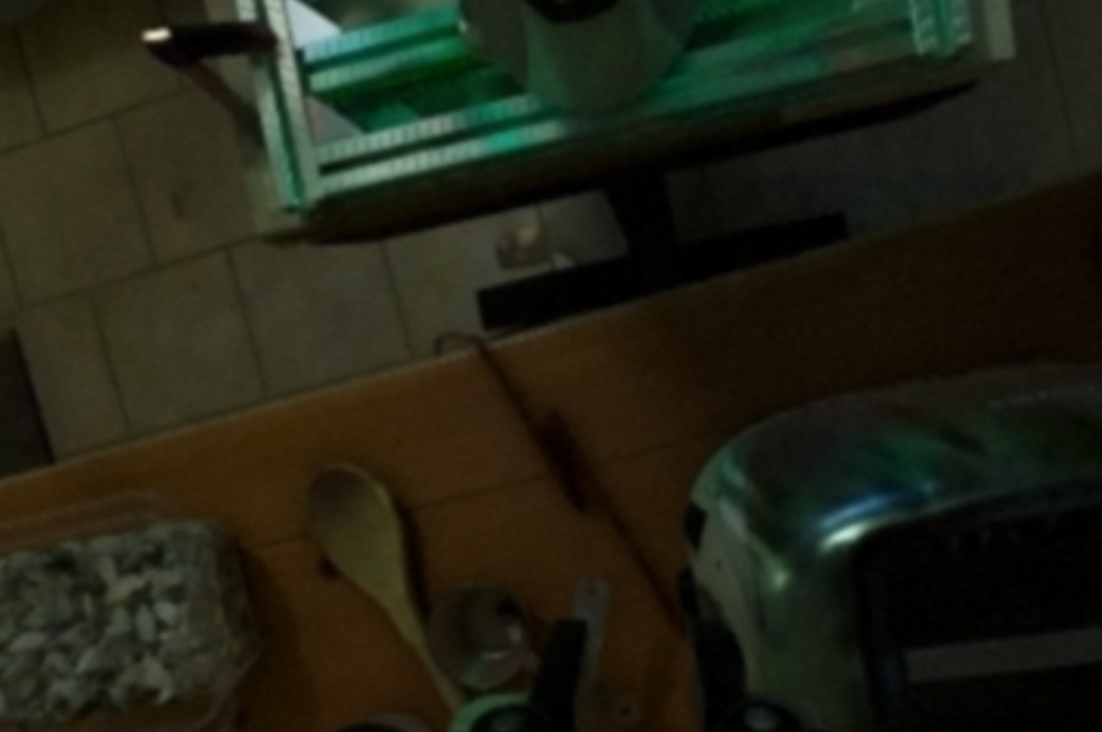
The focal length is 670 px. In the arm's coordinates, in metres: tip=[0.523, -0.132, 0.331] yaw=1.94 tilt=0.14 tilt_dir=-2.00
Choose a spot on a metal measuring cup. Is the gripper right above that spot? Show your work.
Metal measuring cup: pixel (448, 631)
Going straight down, the gripper lands at: (677, 496)
Error right in the image ≈ -0.137 m
Error up in the image ≈ -0.082 m
Image right, in the arm's axes = (cos(yaw), sin(yaw)) = (cos(1.94), sin(1.94)) = (-0.361, 0.933)
Image up, in the arm's axes = (-sin(yaw), cos(yaw)) = (-0.933, -0.361)
Move = error right · image right + error up · image up = -0.137 · (-0.361, 0.933) + (-0.082) · (-0.933, -0.361) = (0.126, -0.098) m
New position = tip + move = (0.523, -0.132) + (0.126, -0.098) = (0.649, -0.230) m
Length of the move = √(0.126² + (-0.098)²) = 0.160 m
Lined up (within 0.02 m)? 0.160 ≥ 0.02, so no
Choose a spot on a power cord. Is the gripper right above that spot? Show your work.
Power cord: pixel (557, 429)
Going straight down, the gripper lands at: (677, 496)
Error right in the image ≈ -0.070 m
Error up in the image ≈ 0.040 m
Image right, in the arm's axes = (cos(yaw), sin(yaw)) = (cos(1.94), sin(1.94)) = (-0.361, 0.933)
Image up, in the arm's axes = (-sin(yaw), cos(yaw)) = (-0.933, -0.361)
Move = error right · image right + error up · image up = -0.070 · (-0.361, 0.933) + 0.040 · (-0.933, -0.361) = (-0.012, -0.080) m
New position = tip + move = (0.523, -0.132) + (-0.012, -0.080) = (0.511, -0.212) m
Length of the move = √((-0.012)² + (-0.080)²) = 0.081 m
Lined up (within 0.02 m)? 0.081 ≥ 0.02, so no
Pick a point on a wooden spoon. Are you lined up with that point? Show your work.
Wooden spoon: pixel (355, 541)
Going straight down, the gripper lands at: (677, 496)
Error right in the image ≈ -0.195 m
Error up in the image ≈ -0.028 m
Image right, in the arm's axes = (cos(yaw), sin(yaw)) = (cos(1.94), sin(1.94)) = (-0.361, 0.933)
Image up, in the arm's axes = (-sin(yaw), cos(yaw)) = (-0.933, -0.361)
Move = error right · image right + error up · image up = -0.195 · (-0.361, 0.933) + (-0.028) · (-0.933, -0.361) = (0.097, -0.172) m
New position = tip + move = (0.523, -0.132) + (0.097, -0.172) = (0.620, -0.304) m
Length of the move = √(0.097² + (-0.172)²) = 0.197 m
Lined up (within 0.02 m)? 0.197 ≥ 0.02, so no
